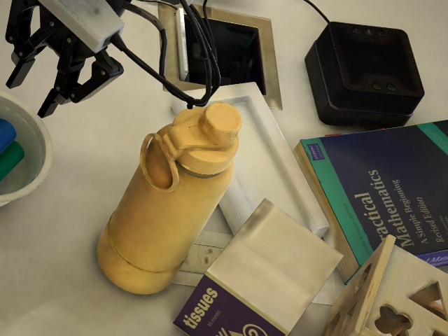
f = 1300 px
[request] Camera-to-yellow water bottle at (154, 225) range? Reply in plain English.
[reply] The depth is 1.33 meters.
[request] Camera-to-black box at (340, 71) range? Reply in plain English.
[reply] The depth is 1.64 meters.
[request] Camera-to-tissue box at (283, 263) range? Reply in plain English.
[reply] The depth is 1.38 meters.
